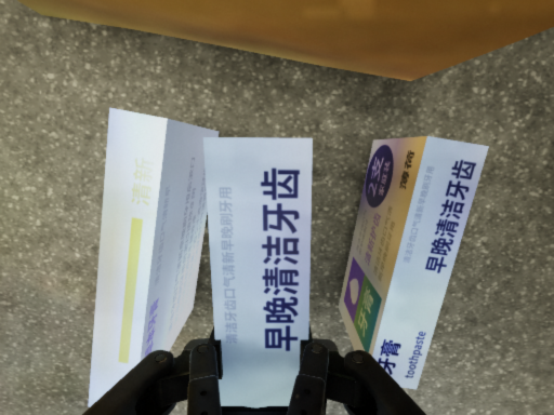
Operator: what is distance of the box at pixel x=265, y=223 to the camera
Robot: It's roughly 13.5 cm from the lens.
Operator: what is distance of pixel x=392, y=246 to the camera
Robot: It's roughly 25.4 cm from the lens.
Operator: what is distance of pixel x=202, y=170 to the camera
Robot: It's roughly 30.8 cm from the lens.
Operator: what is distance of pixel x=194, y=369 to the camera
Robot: It's roughly 12.5 cm from the lens.
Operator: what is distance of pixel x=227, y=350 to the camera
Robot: It's roughly 15.0 cm from the lens.
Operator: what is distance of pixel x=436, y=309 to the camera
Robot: It's roughly 25.2 cm from the lens.
